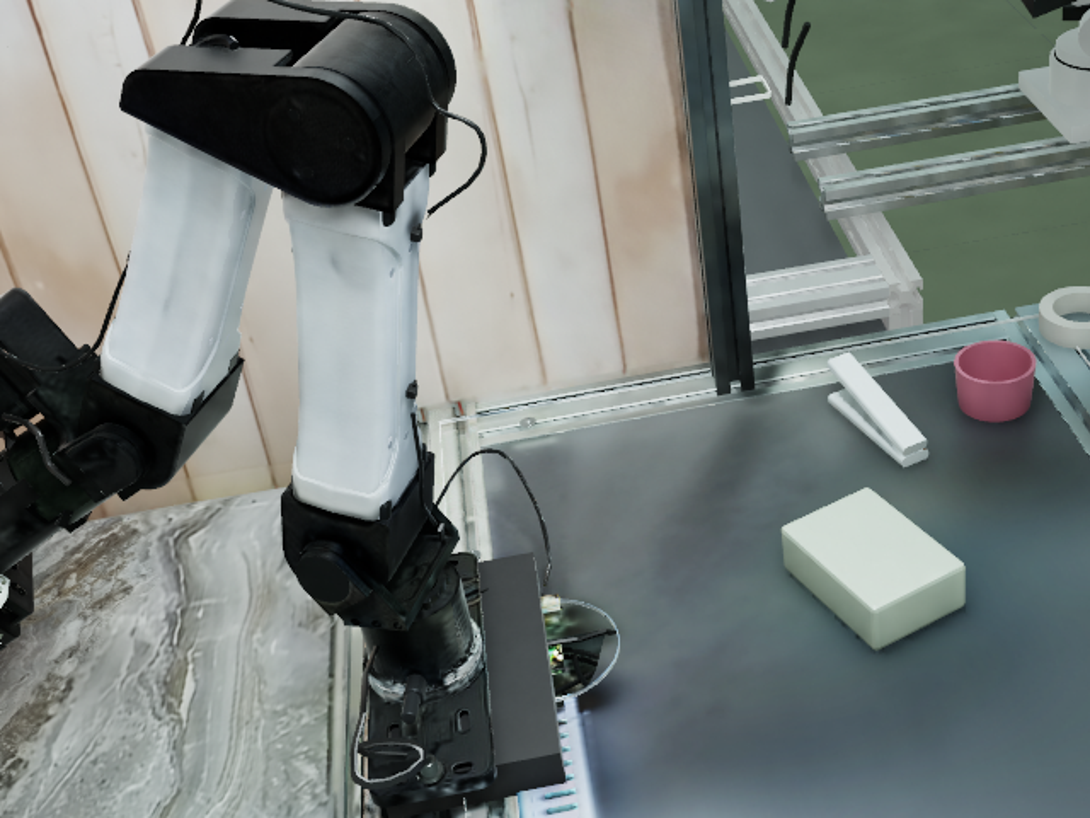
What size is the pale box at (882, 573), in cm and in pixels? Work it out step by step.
True span ≈ 10.5 cm
Edges: (815, 511), (934, 621)
Span in the image = sqrt((934 - 815)^2 + (621 - 511)^2) = 162 px
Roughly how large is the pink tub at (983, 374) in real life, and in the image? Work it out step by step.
True span ≈ 5.5 cm
Edges: (955, 381), (1033, 381)
Span in the image = 1033 - 955 = 78 px
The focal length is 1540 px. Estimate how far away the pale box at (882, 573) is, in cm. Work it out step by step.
Distance = focal length * true span / span in the image = 1540 * 10.5 / 162 = 99.8 cm
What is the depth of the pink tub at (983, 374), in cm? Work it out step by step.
Distance = focal length * true span / span in the image = 1540 * 5.5 / 78 = 108.6 cm
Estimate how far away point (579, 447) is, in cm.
113.9
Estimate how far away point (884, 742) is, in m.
0.87
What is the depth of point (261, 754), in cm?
91.8
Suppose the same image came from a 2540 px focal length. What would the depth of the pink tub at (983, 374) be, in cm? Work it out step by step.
Distance = focal length * true span / span in the image = 2540 * 5.5 / 78 = 179.1 cm
